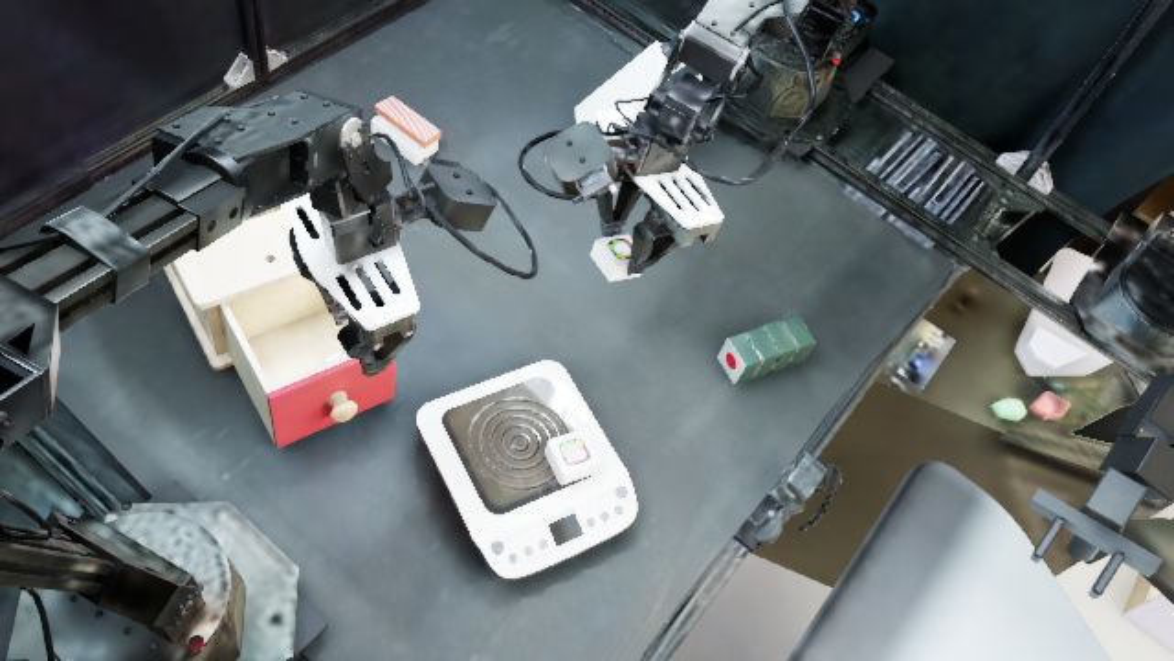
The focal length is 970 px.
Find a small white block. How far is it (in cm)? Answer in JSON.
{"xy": [573, 452], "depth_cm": 86.2}
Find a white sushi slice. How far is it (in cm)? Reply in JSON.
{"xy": [613, 265], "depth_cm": 88.8}
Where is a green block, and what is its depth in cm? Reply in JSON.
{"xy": [740, 368], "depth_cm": 98.2}
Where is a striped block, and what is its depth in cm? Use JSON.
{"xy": [389, 112], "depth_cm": 108.9}
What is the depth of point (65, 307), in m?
0.43
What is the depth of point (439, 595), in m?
0.82
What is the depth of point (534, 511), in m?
0.85
